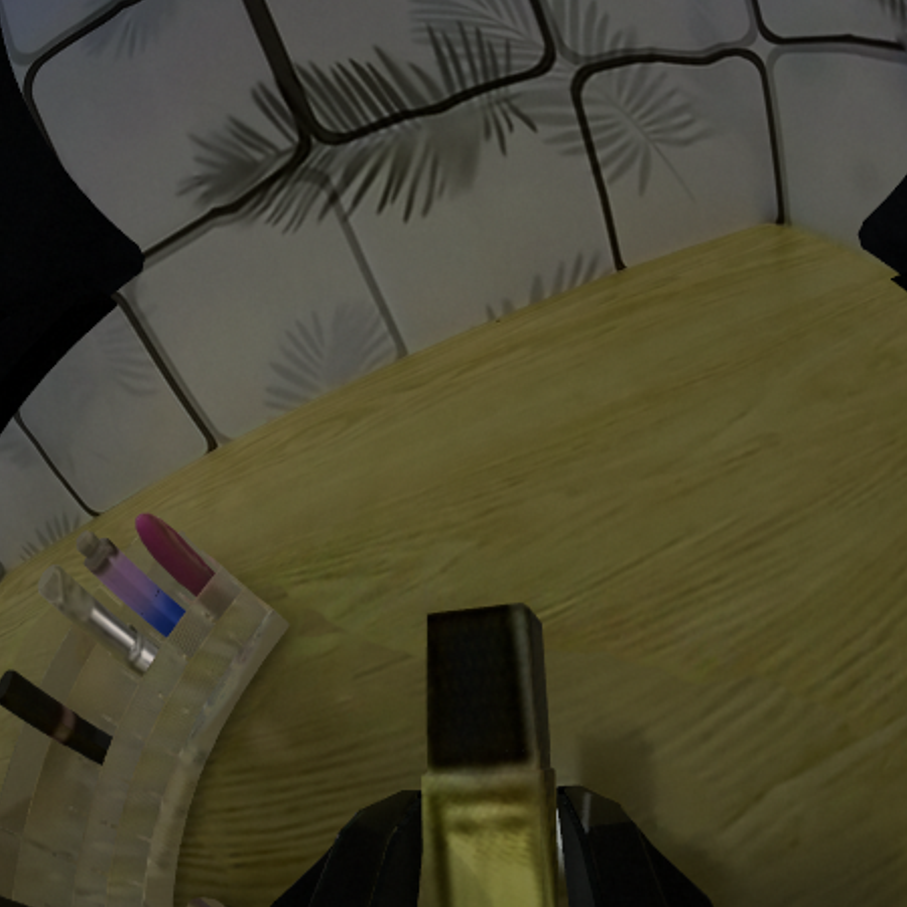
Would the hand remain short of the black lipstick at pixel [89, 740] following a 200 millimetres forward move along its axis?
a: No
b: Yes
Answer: a
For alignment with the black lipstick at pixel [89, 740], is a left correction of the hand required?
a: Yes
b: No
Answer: a
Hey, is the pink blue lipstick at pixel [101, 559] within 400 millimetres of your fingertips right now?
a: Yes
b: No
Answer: a
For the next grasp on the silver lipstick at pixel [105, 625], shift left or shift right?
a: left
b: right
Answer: a
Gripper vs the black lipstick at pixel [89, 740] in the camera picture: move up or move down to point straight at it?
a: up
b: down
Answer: b
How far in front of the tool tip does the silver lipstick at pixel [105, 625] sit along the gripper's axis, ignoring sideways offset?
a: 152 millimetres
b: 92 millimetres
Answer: b
